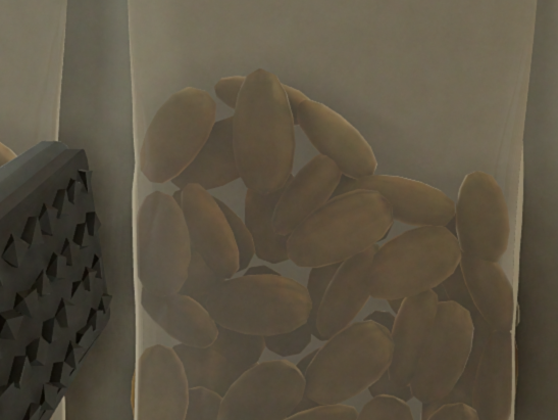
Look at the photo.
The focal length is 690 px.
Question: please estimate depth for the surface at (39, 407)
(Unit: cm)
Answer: 7.3 cm

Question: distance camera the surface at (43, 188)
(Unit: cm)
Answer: 7.8 cm

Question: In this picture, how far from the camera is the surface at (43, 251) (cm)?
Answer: 7.8 cm

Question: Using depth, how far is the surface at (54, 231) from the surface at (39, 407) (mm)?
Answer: 20 mm

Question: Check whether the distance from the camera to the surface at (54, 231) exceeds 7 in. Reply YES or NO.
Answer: NO

